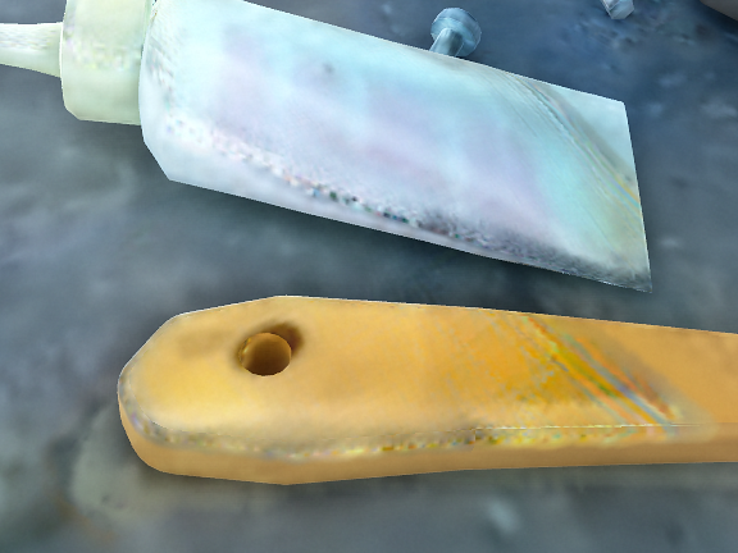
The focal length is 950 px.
Question: Which is farther from the spot the photo was taken from, the white squeeze bottle seen at <379, 146> or the short screw seen at <452, 36>?
Answer: the short screw

Question: Is the spot at <601, 280> further away from the camera than the spot at <540, 507>?
Answer: yes

Question: What's the distance to the spot at <631, 327> from the camera position in centimetres?
Answer: 14.2 cm

